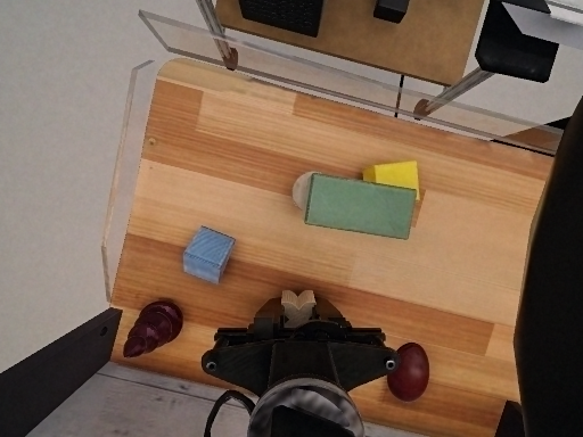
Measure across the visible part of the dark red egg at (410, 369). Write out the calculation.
Actual size: about 4.6 cm
Endpoints: (399, 400), (420, 346)
Size in pixels = sqrt((420 - 399)^2 + (400 - 346)^2) = 58 px
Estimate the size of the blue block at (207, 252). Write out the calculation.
Actual size: about 3.8 cm
Endpoints: (198, 276), (215, 231)
Size in pixels = sqrt((215 - 198)^2 + (276 - 231)^2) = 48 px
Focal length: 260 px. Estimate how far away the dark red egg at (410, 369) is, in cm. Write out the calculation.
Depth = focal length * actual size / size in pixels = 260 * 4.6 / 58 = 20.6 cm
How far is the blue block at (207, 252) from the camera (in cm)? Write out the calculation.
Depth = focal length * actual size / size in pixels = 260 * 3.8 / 48 = 20.6 cm
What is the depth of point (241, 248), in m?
0.209
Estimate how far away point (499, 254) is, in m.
0.212
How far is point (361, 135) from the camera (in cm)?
20.4
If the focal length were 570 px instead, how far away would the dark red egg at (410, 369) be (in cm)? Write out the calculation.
Depth = focal length * actual size / size in pixels = 570 * 4.6 / 58 = 45.2 cm
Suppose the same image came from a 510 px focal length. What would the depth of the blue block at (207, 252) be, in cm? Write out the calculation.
Depth = focal length * actual size / size in pixels = 510 * 3.8 / 48 = 40.4 cm
